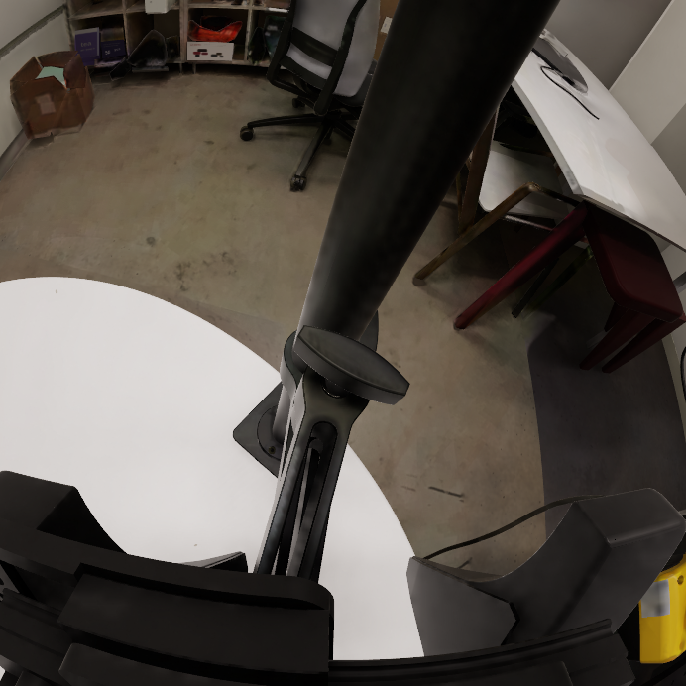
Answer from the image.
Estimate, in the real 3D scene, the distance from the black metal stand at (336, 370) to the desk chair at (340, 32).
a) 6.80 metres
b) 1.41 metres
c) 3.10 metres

b

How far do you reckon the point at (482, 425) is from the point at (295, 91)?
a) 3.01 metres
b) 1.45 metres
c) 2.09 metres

b

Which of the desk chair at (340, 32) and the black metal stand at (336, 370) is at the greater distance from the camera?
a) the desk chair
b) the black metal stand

a

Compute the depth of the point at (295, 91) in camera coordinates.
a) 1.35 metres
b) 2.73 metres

a

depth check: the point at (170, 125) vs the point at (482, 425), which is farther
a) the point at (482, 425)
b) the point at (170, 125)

b

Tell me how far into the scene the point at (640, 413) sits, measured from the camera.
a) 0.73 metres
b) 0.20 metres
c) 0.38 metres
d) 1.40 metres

d

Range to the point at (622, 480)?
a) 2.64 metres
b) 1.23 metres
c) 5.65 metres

b

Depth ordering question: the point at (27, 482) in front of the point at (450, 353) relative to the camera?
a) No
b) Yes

b

